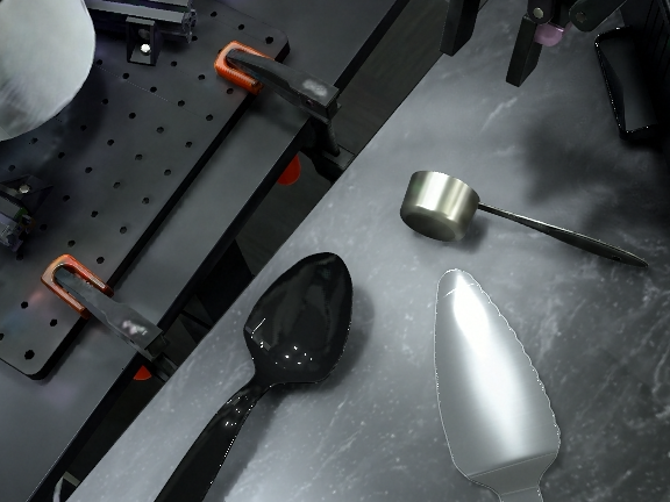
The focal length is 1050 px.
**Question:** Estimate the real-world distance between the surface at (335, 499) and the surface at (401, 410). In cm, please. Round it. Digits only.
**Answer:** 6

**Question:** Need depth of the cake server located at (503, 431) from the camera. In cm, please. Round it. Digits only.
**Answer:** 55

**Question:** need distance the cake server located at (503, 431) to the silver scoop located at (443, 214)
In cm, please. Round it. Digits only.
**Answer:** 12

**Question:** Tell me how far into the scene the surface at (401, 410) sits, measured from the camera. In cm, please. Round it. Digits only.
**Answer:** 58

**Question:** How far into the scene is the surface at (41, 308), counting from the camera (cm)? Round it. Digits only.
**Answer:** 71

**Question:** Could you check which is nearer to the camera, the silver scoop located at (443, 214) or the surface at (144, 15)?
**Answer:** silver scoop located at (443, 214)

